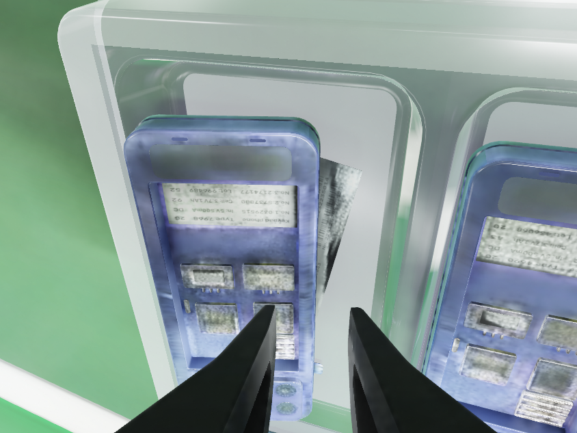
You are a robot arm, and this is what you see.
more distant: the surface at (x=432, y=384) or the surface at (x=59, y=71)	The surface at (x=59, y=71)
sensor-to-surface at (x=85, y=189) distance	6.7 in
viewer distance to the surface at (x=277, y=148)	4.4 in
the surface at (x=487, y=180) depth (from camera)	3.9 in
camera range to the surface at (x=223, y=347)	6.4 in
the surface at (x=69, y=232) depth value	7.5 in
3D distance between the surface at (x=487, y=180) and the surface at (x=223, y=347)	4.5 in
